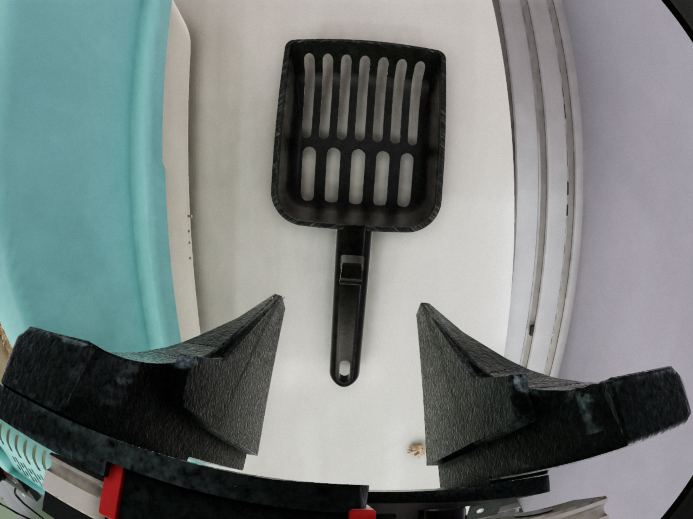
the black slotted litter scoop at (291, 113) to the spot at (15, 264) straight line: 6.7in
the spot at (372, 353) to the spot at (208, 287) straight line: 5.2in
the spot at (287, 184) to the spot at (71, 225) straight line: 5.3in
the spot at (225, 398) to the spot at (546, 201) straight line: 10.1in
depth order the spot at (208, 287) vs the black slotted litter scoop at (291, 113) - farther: The spot at (208, 287)
